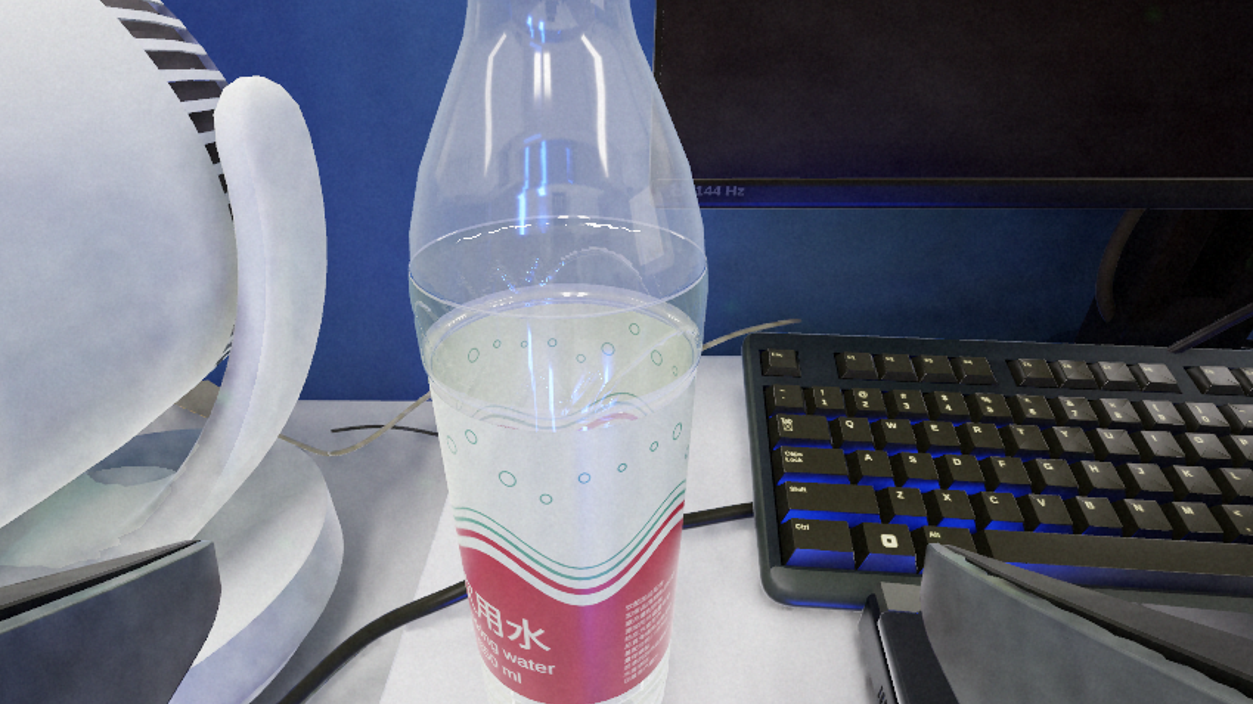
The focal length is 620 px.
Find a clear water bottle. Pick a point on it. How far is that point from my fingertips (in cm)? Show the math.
Where the fingertips would meet: pixel (568, 586), depth ≈ 7.7 cm
Clear water bottle: pixel (520, 381), depth ≈ 11.5 cm
Forward = object depth − fingertip depth = 11.5 − 7.7 = 3.8 cm
Right of the fingertips ≈ -1.1 cm
Down from the fingertips ≈ -2.7 cm
Straight-line distance = √(forward² + right² + down²) = √(3.8² + (-1.1)² + (-2.7)²) = 4.8 cm
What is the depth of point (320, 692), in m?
0.277
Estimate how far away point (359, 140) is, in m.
0.384
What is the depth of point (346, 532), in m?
0.364
